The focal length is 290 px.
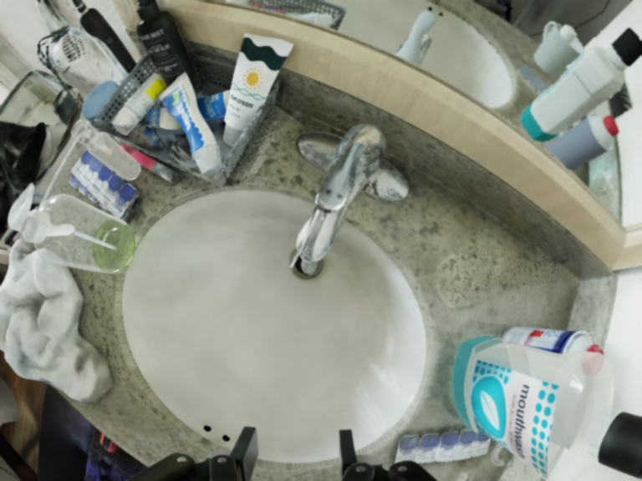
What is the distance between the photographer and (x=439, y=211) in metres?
0.36

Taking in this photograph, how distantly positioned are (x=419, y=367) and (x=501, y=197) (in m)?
0.25

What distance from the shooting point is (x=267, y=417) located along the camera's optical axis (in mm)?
371

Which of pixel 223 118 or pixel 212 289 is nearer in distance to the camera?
pixel 223 118

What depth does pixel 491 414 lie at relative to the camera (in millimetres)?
228

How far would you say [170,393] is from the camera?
1.077ft

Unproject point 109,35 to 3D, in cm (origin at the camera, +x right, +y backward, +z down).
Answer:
(-27.5, -23.9, -26.6)

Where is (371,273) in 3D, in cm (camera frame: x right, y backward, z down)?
(8.0, -45.4, 5.2)

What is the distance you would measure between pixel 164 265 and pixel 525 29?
1.612 feet

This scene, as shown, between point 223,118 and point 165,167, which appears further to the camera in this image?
point 223,118

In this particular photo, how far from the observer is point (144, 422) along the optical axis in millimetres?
284

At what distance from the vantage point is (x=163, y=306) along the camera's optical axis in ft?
1.25

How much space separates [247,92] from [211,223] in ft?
0.72

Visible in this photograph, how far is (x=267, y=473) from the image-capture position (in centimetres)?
28.5

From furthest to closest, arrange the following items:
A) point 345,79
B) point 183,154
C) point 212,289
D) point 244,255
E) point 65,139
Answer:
point 65,139 → point 244,255 → point 212,289 → point 183,154 → point 345,79

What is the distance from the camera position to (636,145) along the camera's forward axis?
5.46 inches

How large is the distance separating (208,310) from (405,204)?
1.100 ft
